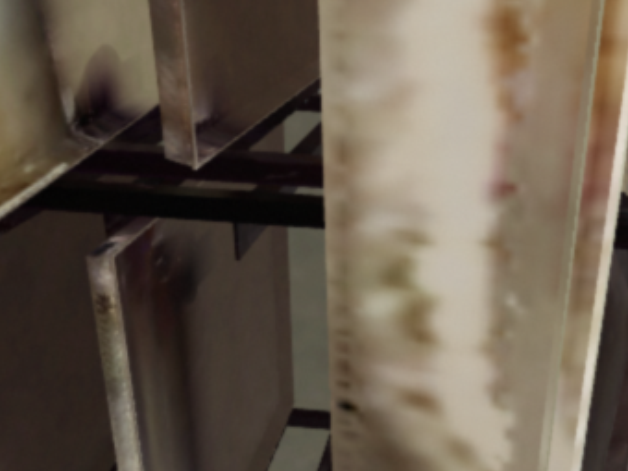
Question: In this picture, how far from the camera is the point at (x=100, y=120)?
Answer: around 0.585 m

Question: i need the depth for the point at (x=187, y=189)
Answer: around 0.567 m

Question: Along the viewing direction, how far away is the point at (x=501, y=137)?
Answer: around 0.050 m

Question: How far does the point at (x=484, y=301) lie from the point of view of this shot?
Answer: around 0.055 m

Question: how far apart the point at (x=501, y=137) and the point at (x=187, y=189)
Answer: around 0.530 m

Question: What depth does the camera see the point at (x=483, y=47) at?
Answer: around 0.048 m

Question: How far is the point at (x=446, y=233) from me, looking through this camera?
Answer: around 0.054 m

